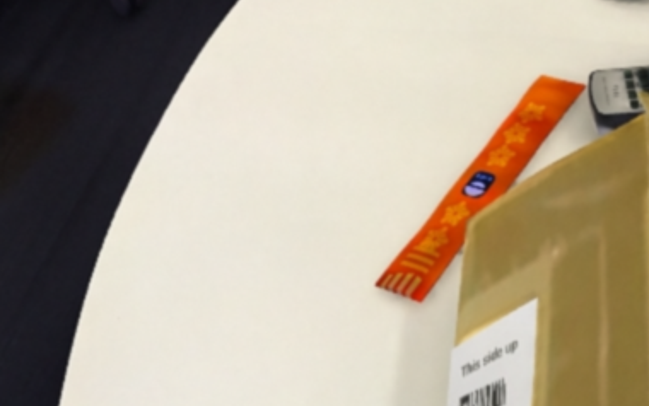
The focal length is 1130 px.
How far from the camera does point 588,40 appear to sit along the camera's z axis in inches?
30.91

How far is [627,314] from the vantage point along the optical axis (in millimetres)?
449

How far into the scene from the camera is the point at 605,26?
0.79 m

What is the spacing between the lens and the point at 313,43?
2.790ft

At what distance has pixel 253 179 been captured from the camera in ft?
2.42

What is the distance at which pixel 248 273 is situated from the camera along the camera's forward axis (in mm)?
671

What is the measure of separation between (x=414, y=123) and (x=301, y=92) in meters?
0.10

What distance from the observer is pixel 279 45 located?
2.815ft

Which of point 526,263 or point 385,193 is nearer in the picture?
point 526,263

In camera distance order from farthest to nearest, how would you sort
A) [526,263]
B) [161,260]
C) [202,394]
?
[161,260] → [202,394] → [526,263]

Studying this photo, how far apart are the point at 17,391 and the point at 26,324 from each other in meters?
0.14

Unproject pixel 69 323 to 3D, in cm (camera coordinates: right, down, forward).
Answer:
(-40.3, 19.0, 177.6)

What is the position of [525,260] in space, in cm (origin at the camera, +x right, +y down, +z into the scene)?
(9.4, 2.7, 53.0)

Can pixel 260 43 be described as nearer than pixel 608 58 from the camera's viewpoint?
No

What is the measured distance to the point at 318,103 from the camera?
0.79 meters

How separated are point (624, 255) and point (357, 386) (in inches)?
6.93

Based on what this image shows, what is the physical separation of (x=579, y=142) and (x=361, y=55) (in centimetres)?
19.3
